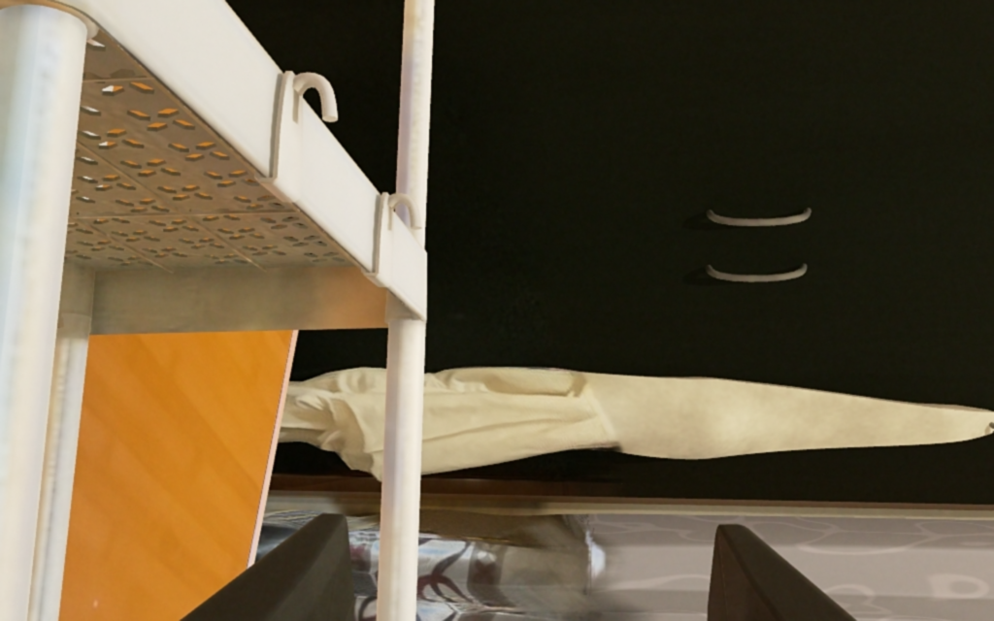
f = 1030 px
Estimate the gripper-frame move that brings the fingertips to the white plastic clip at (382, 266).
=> 2.3 inches left, 3.3 inches down, 10.3 inches forward
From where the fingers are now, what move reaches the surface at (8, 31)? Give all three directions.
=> 3.7 inches left, 1.5 inches up, 3.7 inches forward
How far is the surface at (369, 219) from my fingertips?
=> 11.0 inches
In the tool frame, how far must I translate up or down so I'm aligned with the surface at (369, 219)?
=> 2.6 inches down
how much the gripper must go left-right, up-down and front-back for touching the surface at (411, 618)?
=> 2.0 inches left, 9.6 inches down, 9.8 inches forward
